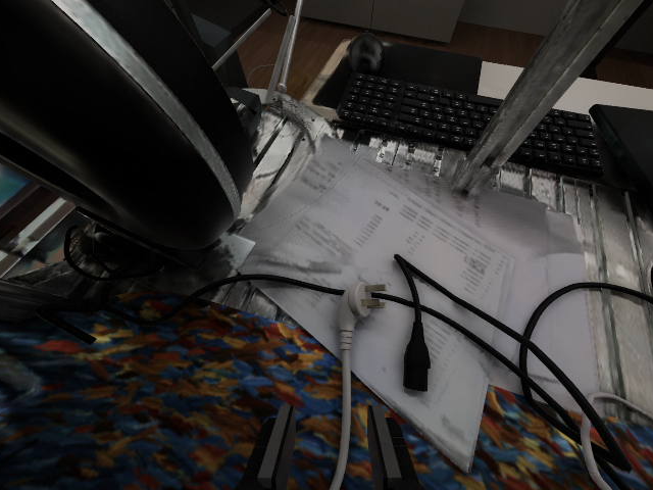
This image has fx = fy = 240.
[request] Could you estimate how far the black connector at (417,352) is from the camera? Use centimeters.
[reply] 21.0cm.
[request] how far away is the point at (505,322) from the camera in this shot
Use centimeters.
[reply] 23.5cm.
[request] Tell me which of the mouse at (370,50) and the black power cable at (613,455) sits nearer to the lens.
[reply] The black power cable.
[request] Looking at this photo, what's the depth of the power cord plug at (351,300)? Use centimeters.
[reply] 21.6cm.
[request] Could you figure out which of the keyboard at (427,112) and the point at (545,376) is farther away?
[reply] The keyboard at (427,112).
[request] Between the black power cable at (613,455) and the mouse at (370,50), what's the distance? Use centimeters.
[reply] 55.2cm.
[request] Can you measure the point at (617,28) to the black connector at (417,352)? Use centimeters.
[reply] 26.2cm.
